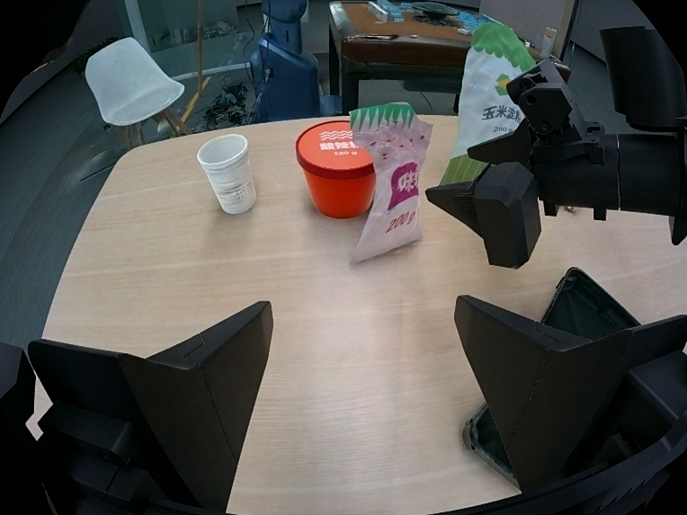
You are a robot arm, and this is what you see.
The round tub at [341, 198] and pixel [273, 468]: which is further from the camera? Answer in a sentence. Measured from the camera, the farther of the round tub at [341, 198] and pixel [273, 468] is the round tub at [341, 198].
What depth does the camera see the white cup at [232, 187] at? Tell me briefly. The depth at the white cup at [232, 187] is 0.411m.
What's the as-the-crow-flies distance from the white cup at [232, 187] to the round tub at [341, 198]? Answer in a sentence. In the real scene, the white cup at [232, 187] and the round tub at [341, 198] are separated by 0.152m, point to point.
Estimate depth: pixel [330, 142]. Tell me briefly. Pixel [330, 142] lies at roughly 0.393m from the camera.
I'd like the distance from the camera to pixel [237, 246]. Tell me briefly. The estimated depth of pixel [237, 246] from the camera is 0.419m.
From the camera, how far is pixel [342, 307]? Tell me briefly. The camera sees pixel [342, 307] at a depth of 0.365m.
